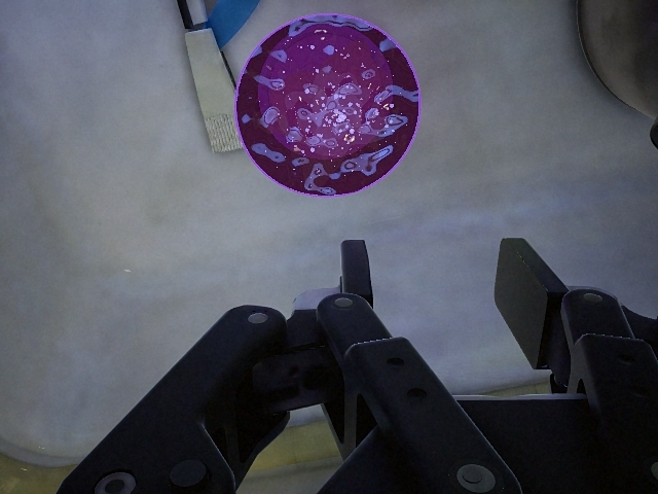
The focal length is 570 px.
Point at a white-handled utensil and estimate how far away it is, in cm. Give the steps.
Pixel: (213, 91)
Endpoints: (202, 29), (231, 150)
Span in pixels = sqrt((231 - 202)^2 + (150 - 29)^2) = 124 px
Real span: about 8.5 cm
Depth = focal length * real span / span in pixels = 570 * 8.5 / 124 = 39.1 cm
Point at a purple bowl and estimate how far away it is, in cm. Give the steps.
Pixel: (319, 107)
Endpoints: (234, 105), (421, 105)
Span in pixels = 421 - 234 = 187 px
Real span: about 12.2 cm
Depth = focal length * real span / span in pixels = 570 * 12.2 / 187 = 37.2 cm
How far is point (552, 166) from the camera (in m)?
0.453
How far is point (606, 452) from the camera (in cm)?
8.3
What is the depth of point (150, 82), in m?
0.410
